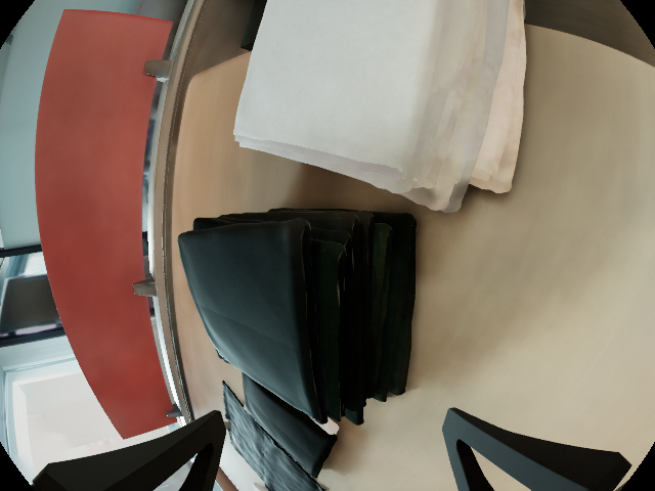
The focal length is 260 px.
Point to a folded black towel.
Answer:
(267, 336)

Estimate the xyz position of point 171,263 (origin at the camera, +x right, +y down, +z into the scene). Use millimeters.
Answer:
(-441, 51, 653)

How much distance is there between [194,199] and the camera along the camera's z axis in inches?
18.26

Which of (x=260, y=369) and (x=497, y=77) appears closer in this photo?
(x=497, y=77)

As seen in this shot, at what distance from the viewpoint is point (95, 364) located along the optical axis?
1.847 ft

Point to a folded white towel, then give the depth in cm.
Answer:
[436, 197], 14.5 cm

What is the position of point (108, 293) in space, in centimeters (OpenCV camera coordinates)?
(-62.7, 13.7, 56.5)

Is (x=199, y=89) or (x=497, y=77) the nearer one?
(x=497, y=77)

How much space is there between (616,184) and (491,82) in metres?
0.099

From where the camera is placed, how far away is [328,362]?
0.155 m

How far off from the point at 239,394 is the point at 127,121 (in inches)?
26.57

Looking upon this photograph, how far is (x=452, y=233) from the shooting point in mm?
165

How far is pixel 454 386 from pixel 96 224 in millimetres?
778

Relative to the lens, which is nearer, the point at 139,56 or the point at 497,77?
the point at 497,77

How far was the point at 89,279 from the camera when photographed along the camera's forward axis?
50.9 cm

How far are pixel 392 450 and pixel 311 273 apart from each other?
0.228m

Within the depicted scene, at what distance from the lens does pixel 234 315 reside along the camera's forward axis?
19.2cm

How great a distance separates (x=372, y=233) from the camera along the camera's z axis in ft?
0.571

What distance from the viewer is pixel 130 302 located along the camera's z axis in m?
0.626
